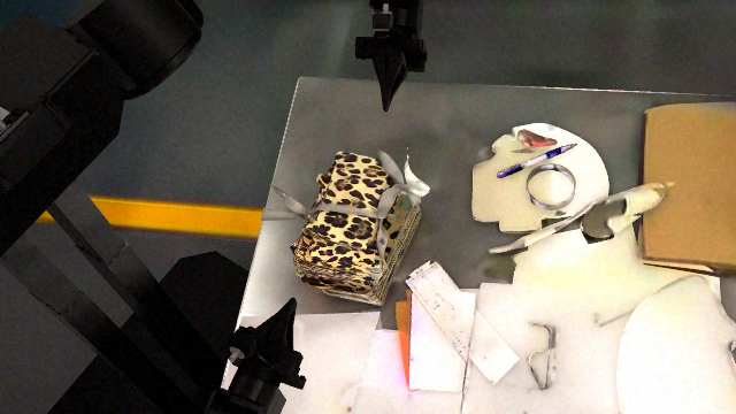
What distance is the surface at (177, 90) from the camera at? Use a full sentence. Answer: As far as I can tell, the surface at (177, 90) is 2.6 m from the camera.
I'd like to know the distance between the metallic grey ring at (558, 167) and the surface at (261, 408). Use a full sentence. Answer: The distance from the metallic grey ring at (558, 167) to the surface at (261, 408) is 0.7 m.
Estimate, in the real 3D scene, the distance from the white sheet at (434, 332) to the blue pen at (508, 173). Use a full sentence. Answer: The segment joining the white sheet at (434, 332) and the blue pen at (508, 173) has a length of 0.3 m.
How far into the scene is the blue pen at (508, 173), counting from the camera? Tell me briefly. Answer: The depth of the blue pen at (508, 173) is 1.4 m.
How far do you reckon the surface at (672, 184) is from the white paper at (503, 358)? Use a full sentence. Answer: Going straight from the surface at (672, 184) to the white paper at (503, 358) covers 0.4 m.
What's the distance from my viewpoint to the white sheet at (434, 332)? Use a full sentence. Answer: The distance from the camera to the white sheet at (434, 332) is 1.3 m.
